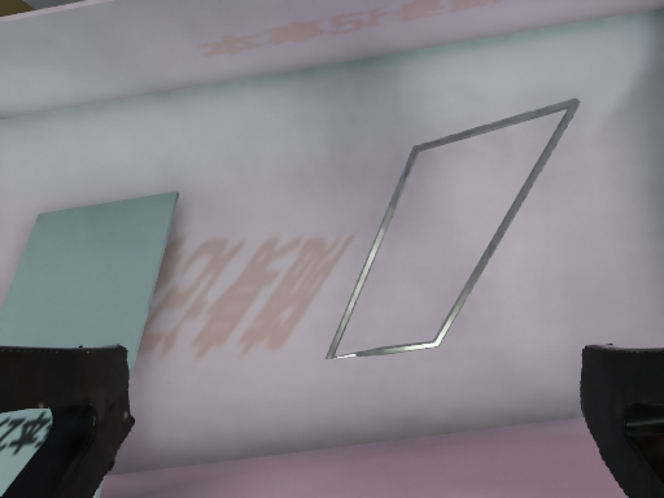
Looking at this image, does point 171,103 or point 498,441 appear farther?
point 171,103

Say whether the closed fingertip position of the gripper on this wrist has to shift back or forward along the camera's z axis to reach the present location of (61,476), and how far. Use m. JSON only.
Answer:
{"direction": "back", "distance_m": 0.020}

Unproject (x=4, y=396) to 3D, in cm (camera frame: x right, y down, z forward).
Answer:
(-3.9, 1.8, 5.6)

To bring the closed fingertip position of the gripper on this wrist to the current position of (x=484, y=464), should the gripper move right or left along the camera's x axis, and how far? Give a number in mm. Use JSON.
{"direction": "right", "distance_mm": 47}

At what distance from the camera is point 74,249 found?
0.617 feet

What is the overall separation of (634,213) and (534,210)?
3.8 centimetres

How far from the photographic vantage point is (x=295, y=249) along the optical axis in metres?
0.19

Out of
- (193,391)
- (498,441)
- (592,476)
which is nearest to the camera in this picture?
(592,476)

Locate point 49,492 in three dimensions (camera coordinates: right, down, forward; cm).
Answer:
(-4.0, 3.5, 6.6)

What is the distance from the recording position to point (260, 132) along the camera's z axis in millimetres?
195

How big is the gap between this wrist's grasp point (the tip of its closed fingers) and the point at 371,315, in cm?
10.3

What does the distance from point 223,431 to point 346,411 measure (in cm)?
5.2

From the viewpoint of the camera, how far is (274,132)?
0.638 feet

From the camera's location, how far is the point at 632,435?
74 millimetres

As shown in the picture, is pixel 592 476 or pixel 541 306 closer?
pixel 592 476

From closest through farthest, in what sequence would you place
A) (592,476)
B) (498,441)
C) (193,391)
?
1. (592,476)
2. (498,441)
3. (193,391)

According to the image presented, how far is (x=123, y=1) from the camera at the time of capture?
0.13 metres

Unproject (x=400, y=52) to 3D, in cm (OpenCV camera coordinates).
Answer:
(2.8, -8.1, 19.1)

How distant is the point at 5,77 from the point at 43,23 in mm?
43

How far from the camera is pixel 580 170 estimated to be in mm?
185

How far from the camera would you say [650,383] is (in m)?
0.07

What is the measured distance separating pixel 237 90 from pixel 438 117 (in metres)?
0.09

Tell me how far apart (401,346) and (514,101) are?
0.385ft

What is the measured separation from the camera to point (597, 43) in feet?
0.61

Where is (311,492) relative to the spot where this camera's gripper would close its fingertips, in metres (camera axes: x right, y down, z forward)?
(-0.011, 0.057, 0.068)

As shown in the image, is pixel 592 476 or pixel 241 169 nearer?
pixel 592 476

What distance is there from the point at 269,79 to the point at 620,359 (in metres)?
0.17
